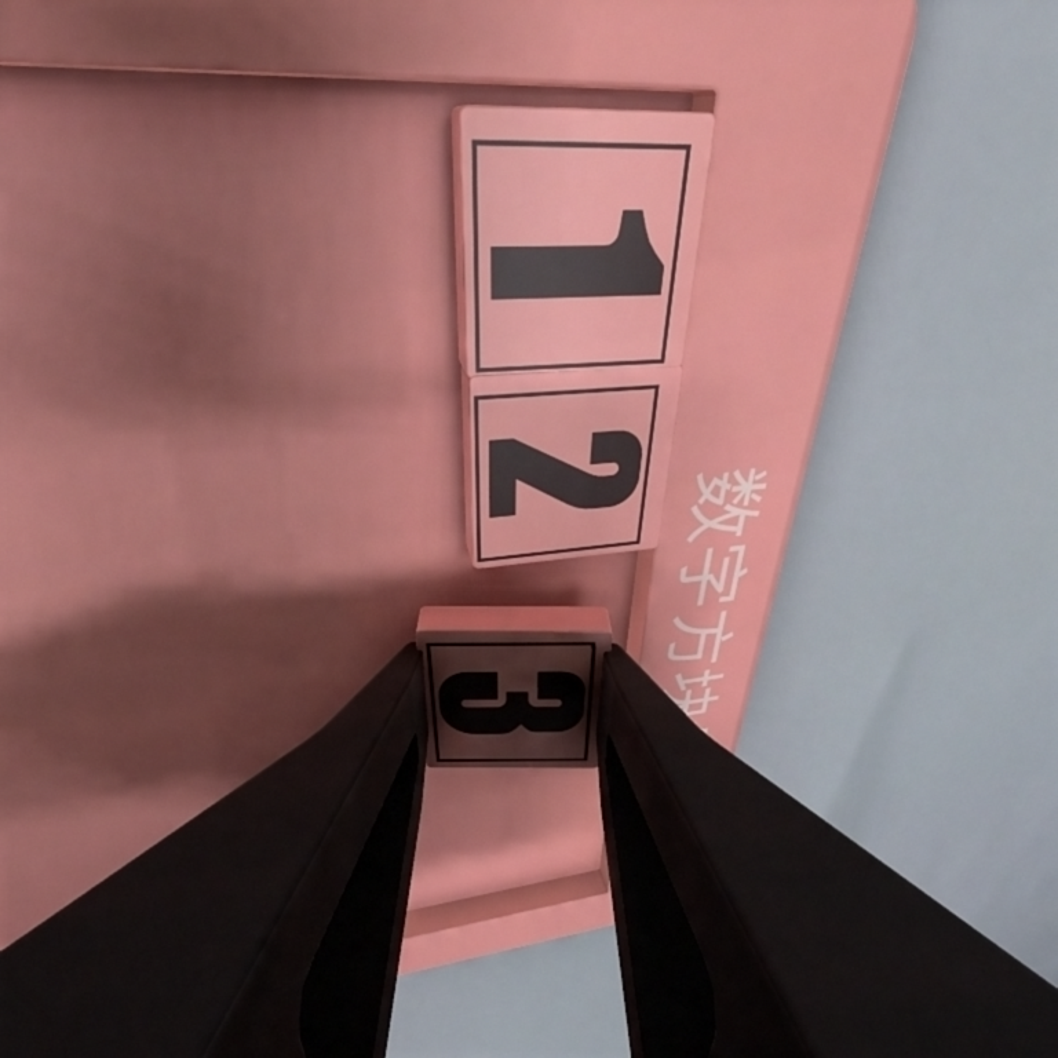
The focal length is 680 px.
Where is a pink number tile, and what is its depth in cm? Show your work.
Location: (522, 699)
Edges: (425, 687), (600, 687)
Span in the image = 600 − 425 = 175 px
True span ≈ 2.8 cm
Depth = focal length × true span ÷ span in the image = 680 × 2.8 ÷ 175 = 10.9 cm
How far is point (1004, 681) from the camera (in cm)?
17.1
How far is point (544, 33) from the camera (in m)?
0.071
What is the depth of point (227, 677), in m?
0.110
